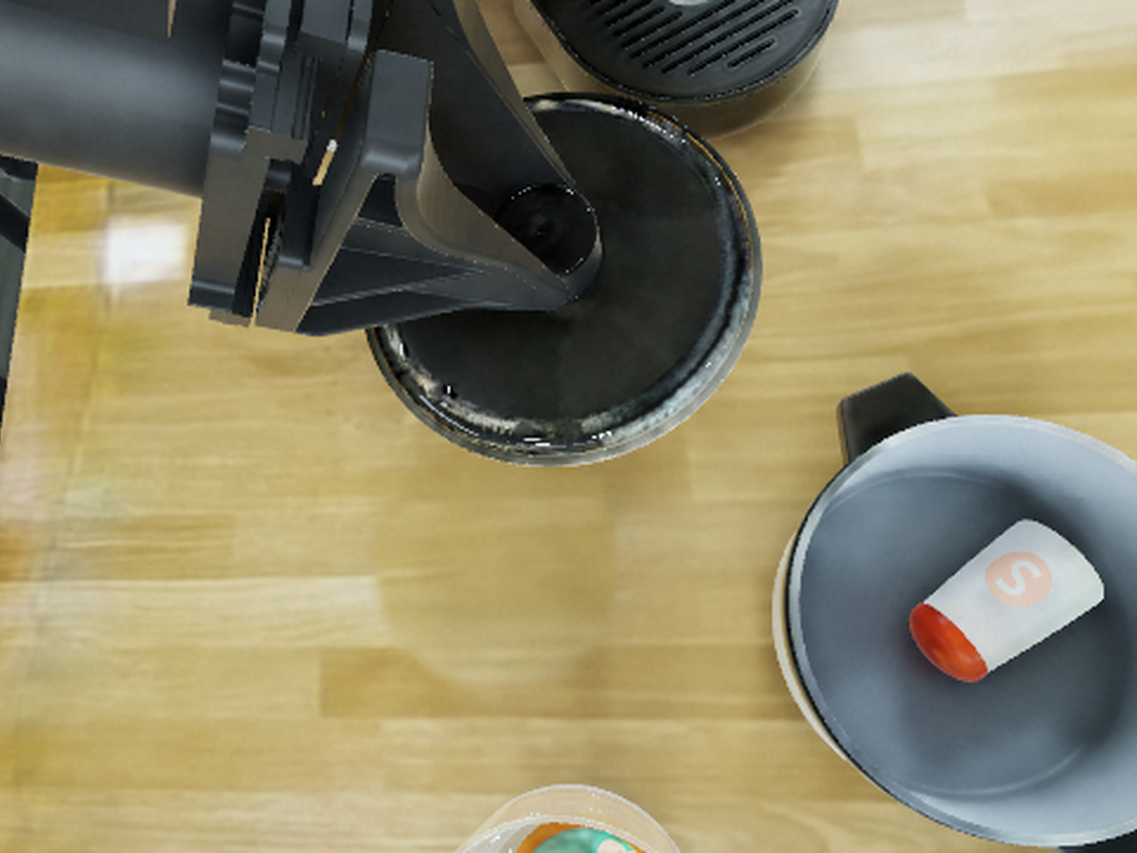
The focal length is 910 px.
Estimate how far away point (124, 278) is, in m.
0.416
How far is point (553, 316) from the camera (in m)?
0.269
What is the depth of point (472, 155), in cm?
25.1
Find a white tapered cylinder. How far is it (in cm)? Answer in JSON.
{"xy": [1026, 610], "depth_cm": 29.3}
